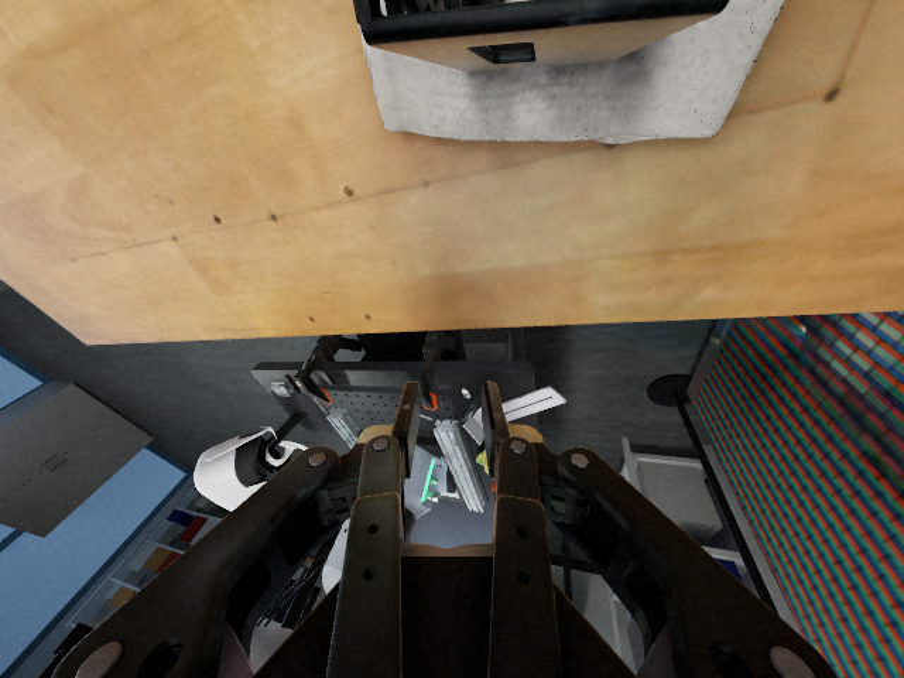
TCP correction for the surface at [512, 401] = right 3.9 in / down 8.0 in
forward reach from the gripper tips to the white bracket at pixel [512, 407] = 10.6 in
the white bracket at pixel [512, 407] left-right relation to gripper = right
